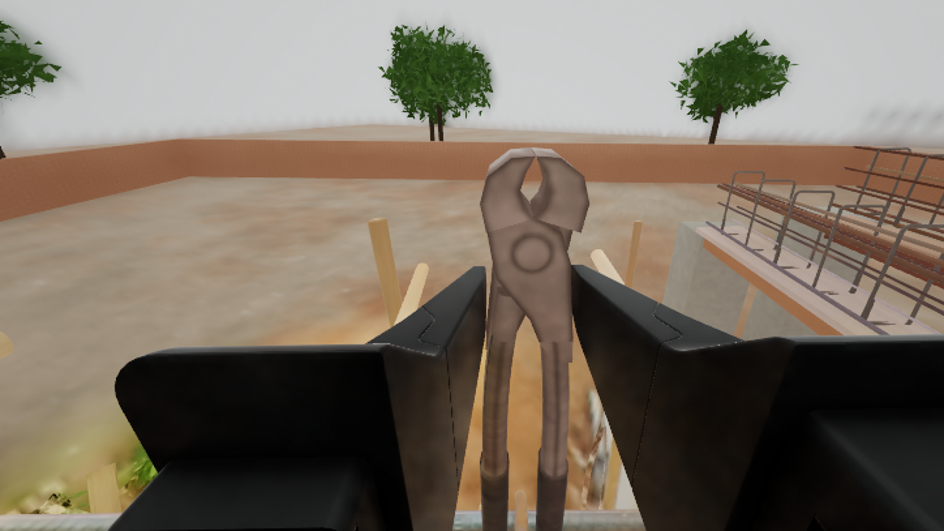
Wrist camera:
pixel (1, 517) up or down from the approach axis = down
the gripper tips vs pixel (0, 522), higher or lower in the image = higher
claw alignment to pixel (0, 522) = 31.6 cm to the left; 18.8 cm down
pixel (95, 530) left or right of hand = left
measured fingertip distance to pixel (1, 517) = 37.3 cm
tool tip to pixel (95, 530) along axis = 3.2 cm
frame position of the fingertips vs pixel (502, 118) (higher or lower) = lower
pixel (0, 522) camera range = 20.9 cm
